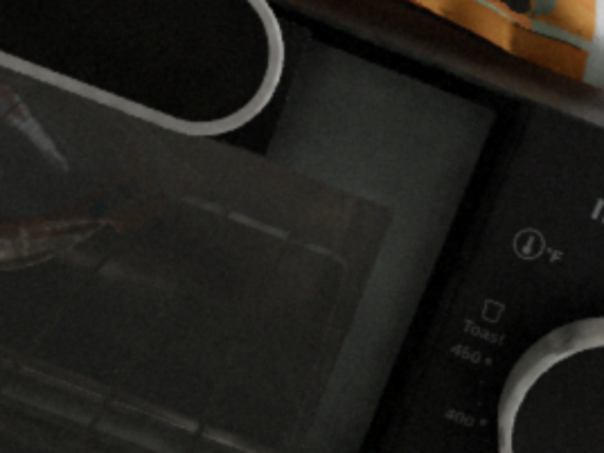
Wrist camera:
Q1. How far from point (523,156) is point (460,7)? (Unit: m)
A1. about 0.034 m

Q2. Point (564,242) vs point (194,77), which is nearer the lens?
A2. point (194,77)

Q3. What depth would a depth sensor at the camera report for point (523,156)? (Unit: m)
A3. about 0.232 m

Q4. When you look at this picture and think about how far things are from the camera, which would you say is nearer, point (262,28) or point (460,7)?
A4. point (262,28)

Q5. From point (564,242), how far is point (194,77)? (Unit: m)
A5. about 0.080 m

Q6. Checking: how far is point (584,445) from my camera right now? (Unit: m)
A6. about 0.223 m

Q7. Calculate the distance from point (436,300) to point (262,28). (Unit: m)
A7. about 0.076 m

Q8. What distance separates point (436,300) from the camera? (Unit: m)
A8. about 0.249 m

